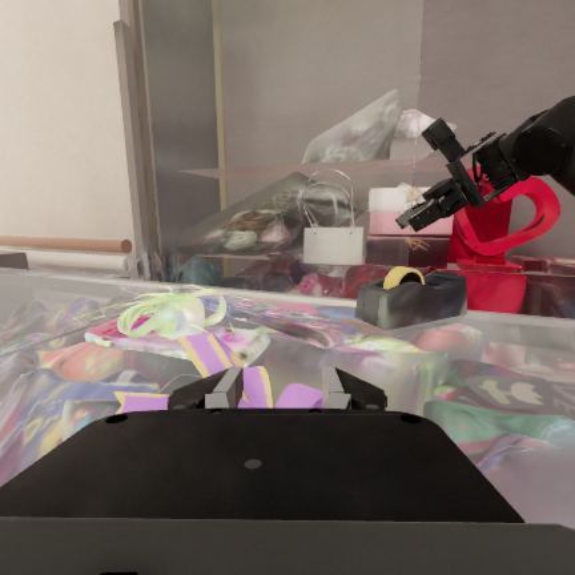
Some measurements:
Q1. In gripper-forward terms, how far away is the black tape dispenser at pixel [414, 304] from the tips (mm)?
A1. 218

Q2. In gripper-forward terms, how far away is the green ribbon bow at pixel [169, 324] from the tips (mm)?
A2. 124

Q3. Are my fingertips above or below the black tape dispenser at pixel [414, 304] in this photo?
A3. below

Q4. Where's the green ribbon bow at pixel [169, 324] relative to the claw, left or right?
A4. left

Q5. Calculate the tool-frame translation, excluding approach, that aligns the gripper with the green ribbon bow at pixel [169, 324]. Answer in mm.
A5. left by 107; up by 17

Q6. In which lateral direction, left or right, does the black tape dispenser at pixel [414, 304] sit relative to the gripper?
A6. right

